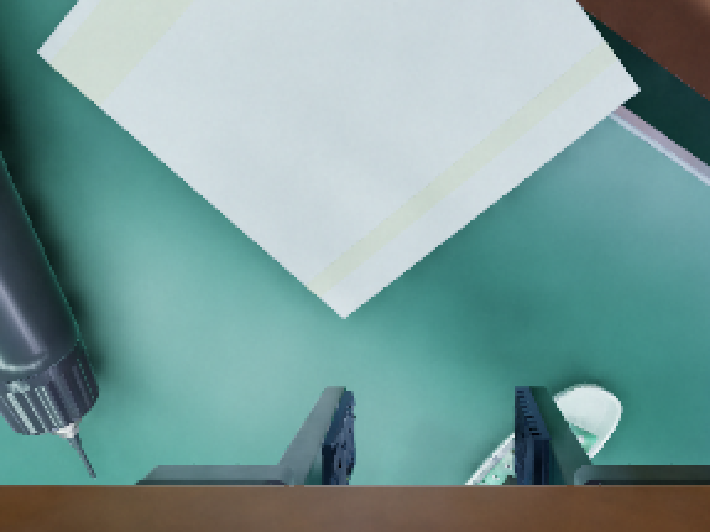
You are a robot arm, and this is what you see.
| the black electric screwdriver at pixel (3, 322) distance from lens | 22.7 centimetres |
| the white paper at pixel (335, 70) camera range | 20.8 centimetres |
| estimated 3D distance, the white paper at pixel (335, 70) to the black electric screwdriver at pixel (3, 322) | 12.7 centimetres |
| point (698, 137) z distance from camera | 96.4 centimetres |
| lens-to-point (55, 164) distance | 23.5 centimetres |
